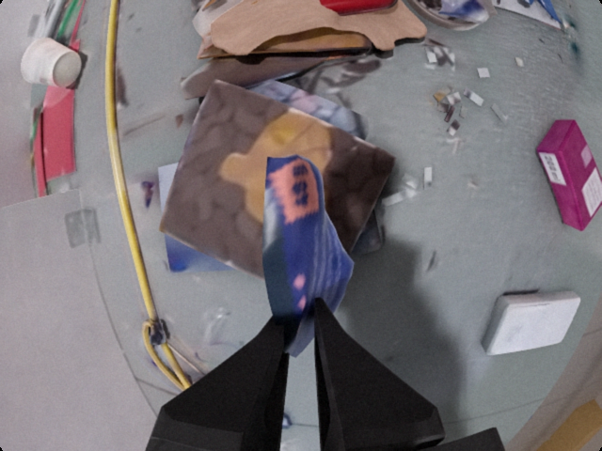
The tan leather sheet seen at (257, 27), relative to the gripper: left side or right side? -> left
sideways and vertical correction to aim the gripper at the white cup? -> 31.8 centimeters left, 19.4 centimeters up
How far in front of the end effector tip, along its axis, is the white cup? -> about 15.6 centimeters
